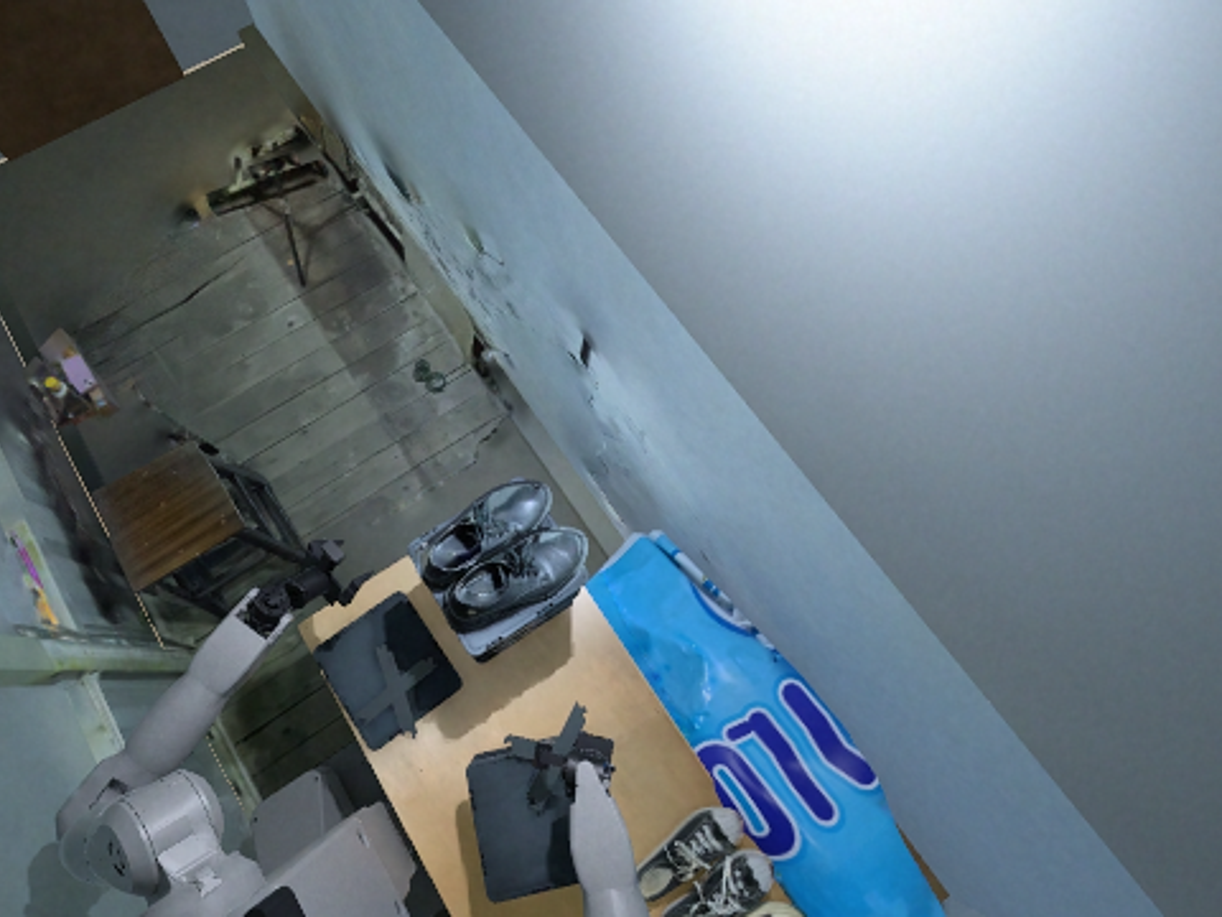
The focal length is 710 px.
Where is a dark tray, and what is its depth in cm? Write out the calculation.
Position in the image: (406, 635)
Endpoints: (341, 701), (435, 638)
Size in the image = √((435 - 341)² + (701 - 638)²) = 113 px
Physical size ≈ 24.5 cm
Depth = focal length · physical size / size in the image = 710 · 24.5 / 113 = 153.9 cm
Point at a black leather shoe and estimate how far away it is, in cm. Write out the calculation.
Position in the image: (431, 564)
Endpoints: (417, 572), (548, 486)
Size in the image = √((548 - 417)² + (572 - 486)²) = 157 px
Physical size ≈ 29.0 cm
Depth = focal length · physical size / size in the image = 710 · 29.0 / 157 = 131.1 cm
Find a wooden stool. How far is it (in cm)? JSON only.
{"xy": [164, 541], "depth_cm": 187.5}
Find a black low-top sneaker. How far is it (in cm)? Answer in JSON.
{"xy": [721, 829], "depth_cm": 146.9}
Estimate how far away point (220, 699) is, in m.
1.245
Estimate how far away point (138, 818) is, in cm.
84.9
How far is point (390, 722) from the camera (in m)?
1.565
